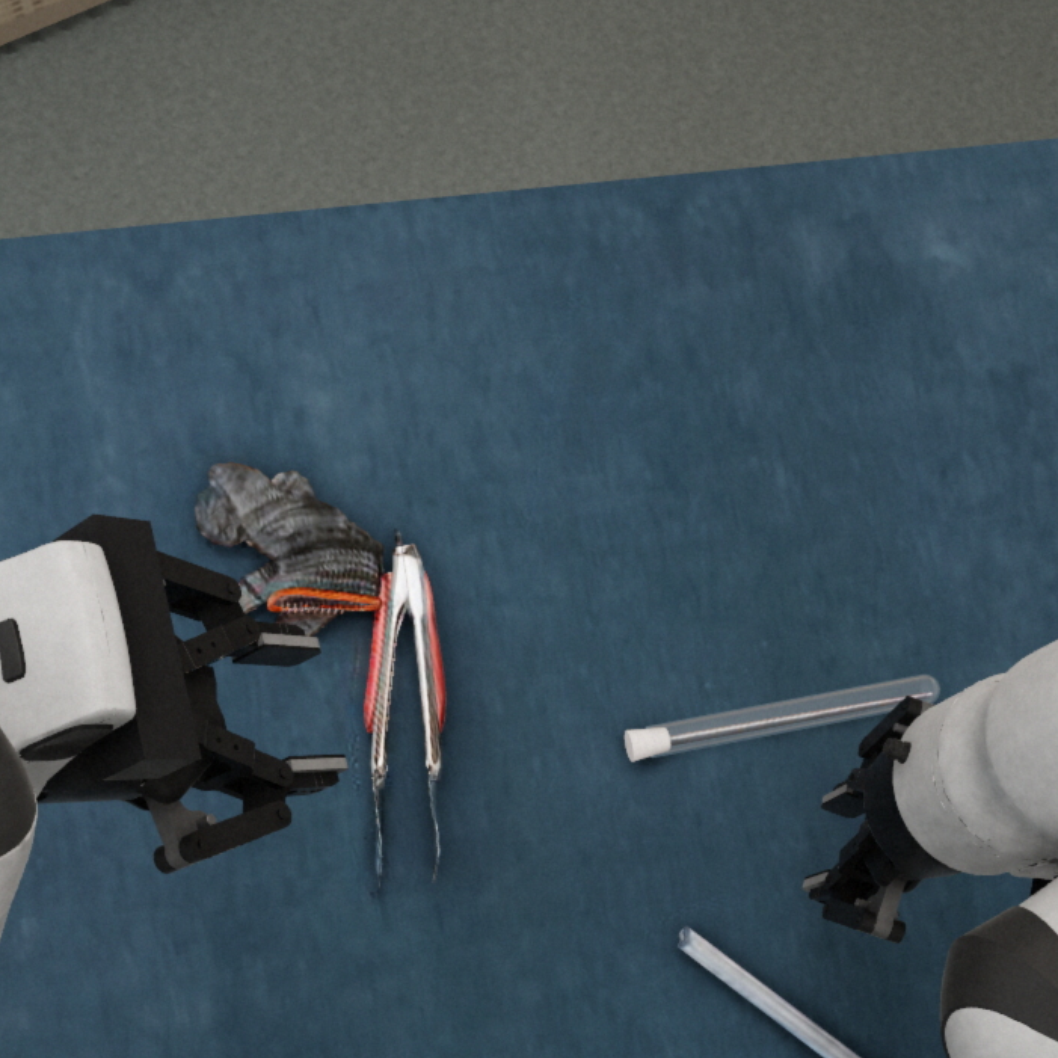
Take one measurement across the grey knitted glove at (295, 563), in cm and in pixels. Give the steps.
Real size ≈ 12.6 cm
Opposite edges: (208, 487), (350, 611)
Size in the image = √((350 − 208)² + (611 − 487)²) = 189 px
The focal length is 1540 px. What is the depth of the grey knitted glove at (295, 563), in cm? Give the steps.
Distance = focal length × real size / size in the image = 1540 × 12.6 / 189 = 102.7 cm
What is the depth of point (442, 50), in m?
1.951
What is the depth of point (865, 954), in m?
0.998
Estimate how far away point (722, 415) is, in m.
1.069
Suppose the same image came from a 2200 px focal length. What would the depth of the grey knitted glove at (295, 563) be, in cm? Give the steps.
Distance = focal length × real size / size in the image = 2200 × 12.6 / 189 = 146.7 cm
